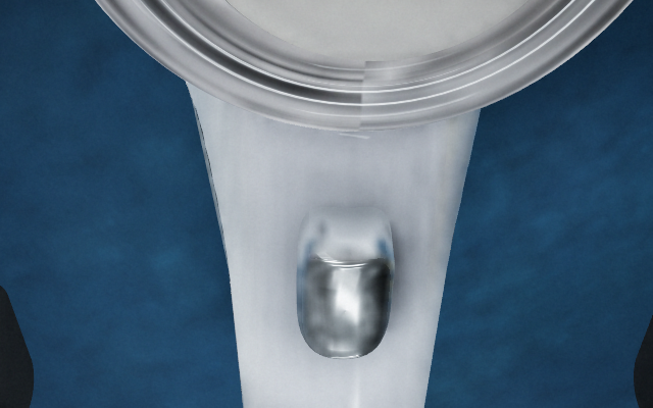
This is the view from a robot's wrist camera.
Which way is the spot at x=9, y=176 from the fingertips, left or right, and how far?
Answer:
Left by 0.083 meters
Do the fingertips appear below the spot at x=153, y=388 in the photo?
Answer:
No
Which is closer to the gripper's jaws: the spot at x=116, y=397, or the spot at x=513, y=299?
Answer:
The spot at x=513, y=299
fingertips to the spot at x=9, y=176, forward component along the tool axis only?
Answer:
0.081 meters
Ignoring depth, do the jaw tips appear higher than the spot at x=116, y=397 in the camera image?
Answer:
Yes
